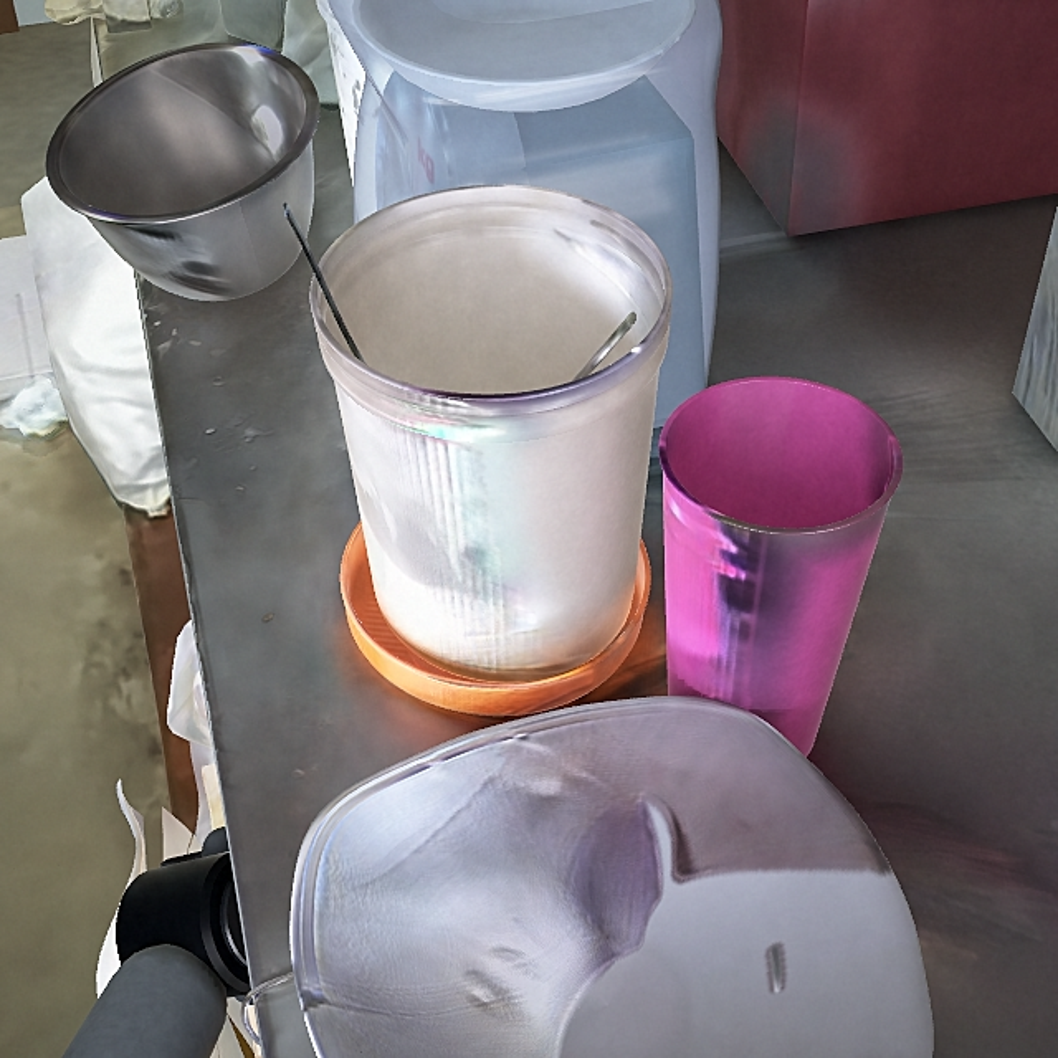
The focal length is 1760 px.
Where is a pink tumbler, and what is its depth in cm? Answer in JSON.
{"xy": [741, 624], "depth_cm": 62.1}
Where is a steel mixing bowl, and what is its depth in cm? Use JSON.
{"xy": [184, 134], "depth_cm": 99.6}
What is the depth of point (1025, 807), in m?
0.680
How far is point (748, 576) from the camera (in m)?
0.603
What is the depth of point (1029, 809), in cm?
67.9
